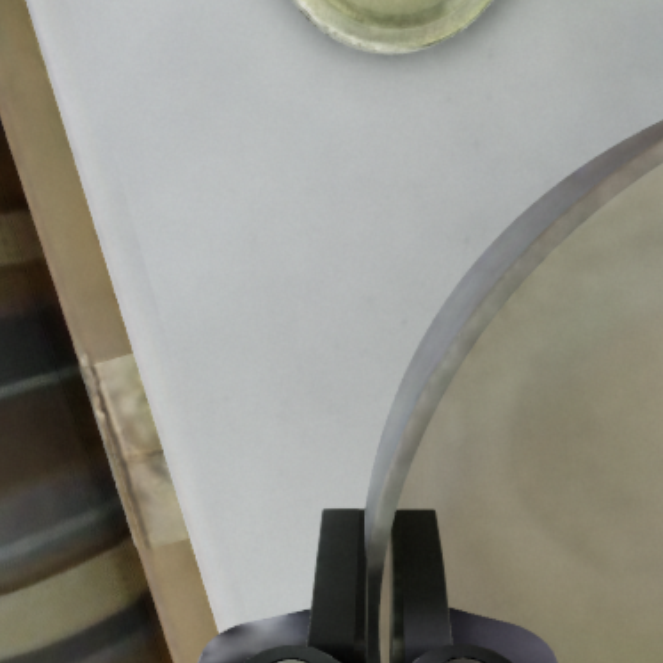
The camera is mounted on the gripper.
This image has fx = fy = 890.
> Need the closer of the surface at (578, 633) and the surface at (569, 214) to the camera.
surface at (569, 214)
> Check whether the distance from the camera to the surface at (656, 397) is below 37 centimeters. Reply YES or NO.
YES.
> does the surface at (519, 315) sit closer to the lens than the surface at (493, 263) does
Reply YES or NO.
NO.
> Need the closer of the surface at (441, 519) and the surface at (395, 475) to the camera.
surface at (395, 475)
